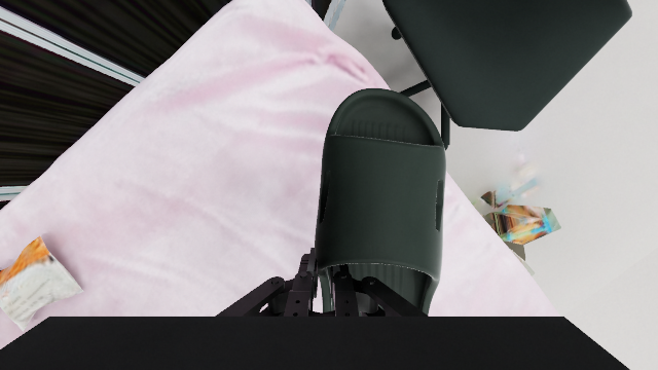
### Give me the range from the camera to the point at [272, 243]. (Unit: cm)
About 33.6 centimetres.

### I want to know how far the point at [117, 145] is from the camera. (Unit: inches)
Around 13.2 inches.

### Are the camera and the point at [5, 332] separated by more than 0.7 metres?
no

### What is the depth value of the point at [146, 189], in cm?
Its depth is about 33.8 centimetres.

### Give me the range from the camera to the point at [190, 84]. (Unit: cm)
It's roughly 32.6 centimetres from the lens.

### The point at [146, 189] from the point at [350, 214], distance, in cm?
About 32.7 centimetres.

